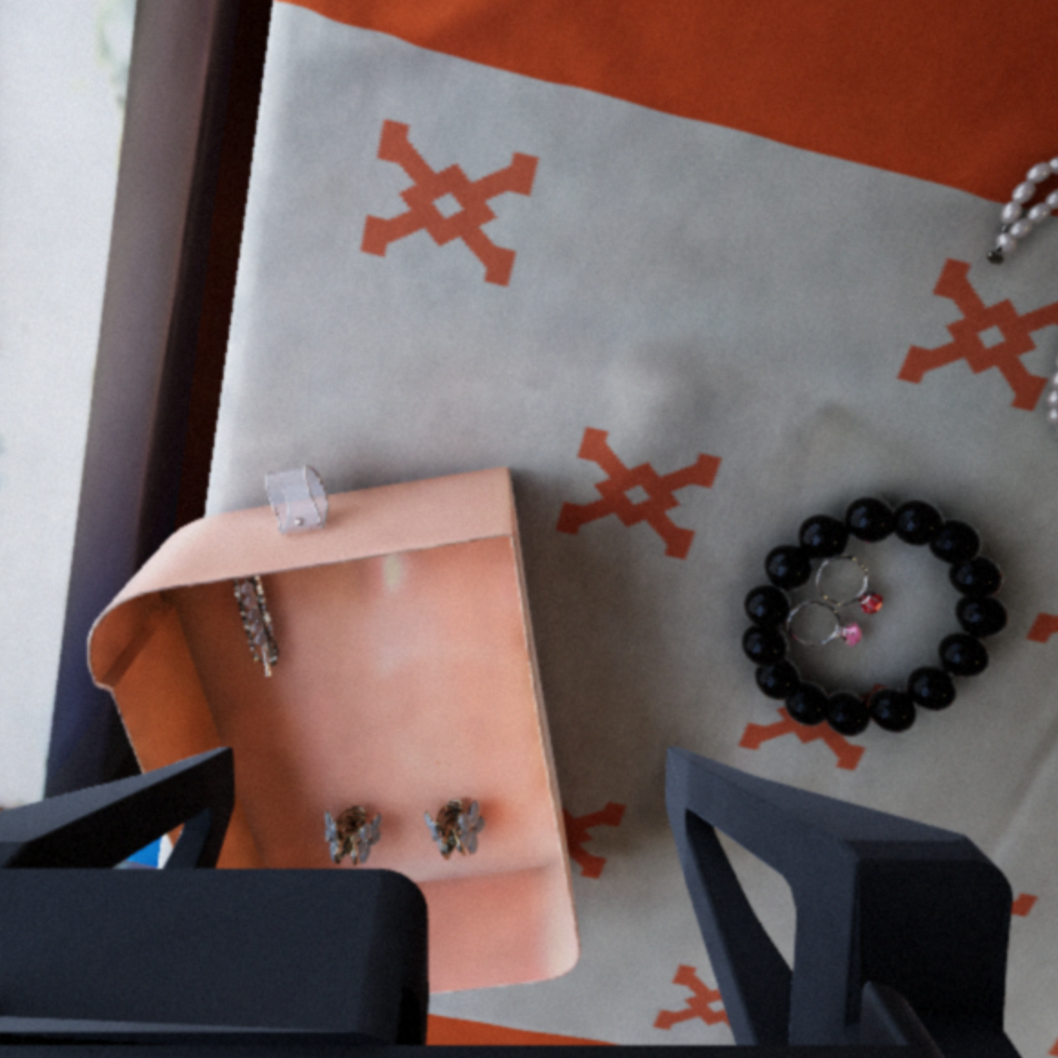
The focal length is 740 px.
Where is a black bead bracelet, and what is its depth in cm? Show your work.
Pixel: (958, 538)
Opposite edges: (754, 680), (983, 555)
Span in pixels = √((983 − 754)² + (680 − 555)²) = 261 px
Actual span ≈ 8.7 cm
Depth = focal length × actual span ÷ span in pixels = 740 × 8.7 ÷ 261 = 24.7 cm
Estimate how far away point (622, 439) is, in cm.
24.9
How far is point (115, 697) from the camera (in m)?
0.226
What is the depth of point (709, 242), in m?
0.229
